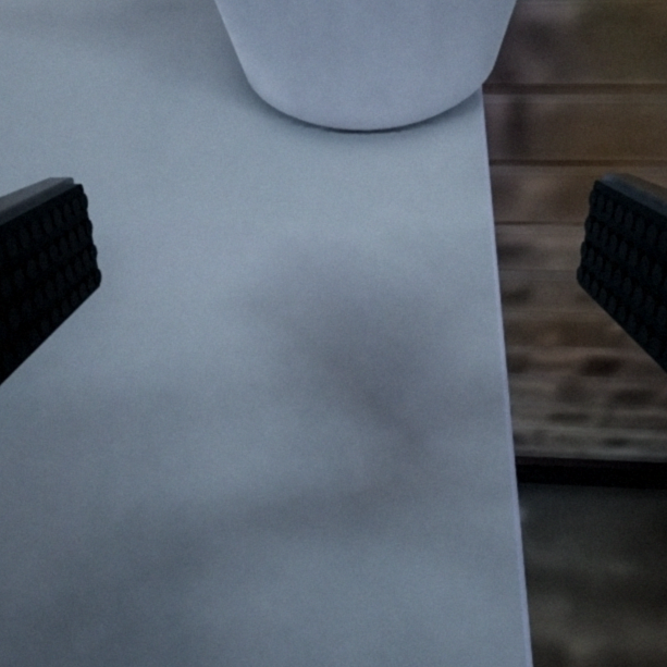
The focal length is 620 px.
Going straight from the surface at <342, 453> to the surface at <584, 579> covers 81.7 centimetres.
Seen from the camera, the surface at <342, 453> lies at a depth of 13.1 centimetres.
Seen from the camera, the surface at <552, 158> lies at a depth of 42.0 centimetres.
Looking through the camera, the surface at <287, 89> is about 17.9 centimetres away.
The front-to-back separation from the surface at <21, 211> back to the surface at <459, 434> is 3.8 centimetres.
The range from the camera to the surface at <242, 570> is 11.9 centimetres.
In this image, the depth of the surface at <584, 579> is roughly 81.4 centimetres.
